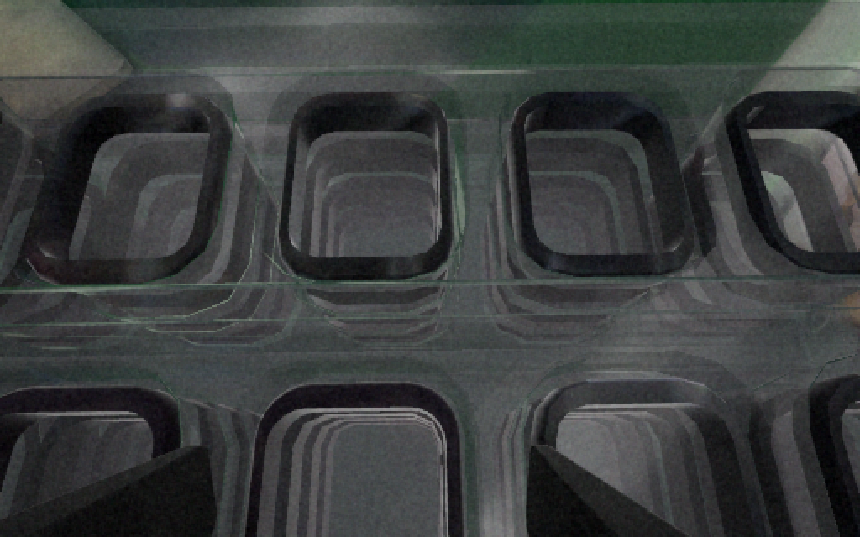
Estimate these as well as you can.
Centering the claw on the spot at (x=857, y=532) means moving it 87 mm right and 17 mm down.
The spot at (x=731, y=420) is located 70 mm from the end effector's fingertips.
In tool coordinates, the vertical delta from the gripper's pointing axis to the spot at (x=378, y=109) is 59 mm up.
In the gripper's forward direction, the gap from the tips to the spot at (x=857, y=532) measures 7 mm.
From the viewpoint of this photo, the spot at (x=378, y=109) is 118 mm away.
